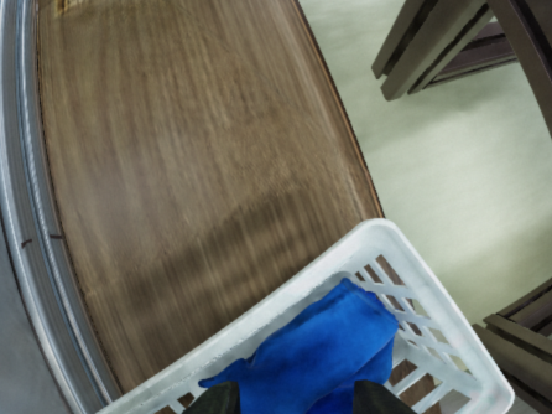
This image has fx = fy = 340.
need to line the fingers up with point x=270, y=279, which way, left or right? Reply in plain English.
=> To grasp point x=270, y=279, the jaws have to slide left.
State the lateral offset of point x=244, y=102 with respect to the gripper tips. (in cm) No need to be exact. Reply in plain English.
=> Laterally, point x=244, y=102 lies away from the gripper tips by 3 cm left.
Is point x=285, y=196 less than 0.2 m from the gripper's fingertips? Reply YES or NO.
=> YES
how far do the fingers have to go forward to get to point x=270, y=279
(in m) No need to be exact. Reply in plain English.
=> Only counting the approach direction, point x=270, y=279 is forward of the fingertip plane by 0.03 m.
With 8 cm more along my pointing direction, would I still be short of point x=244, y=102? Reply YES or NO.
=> NO
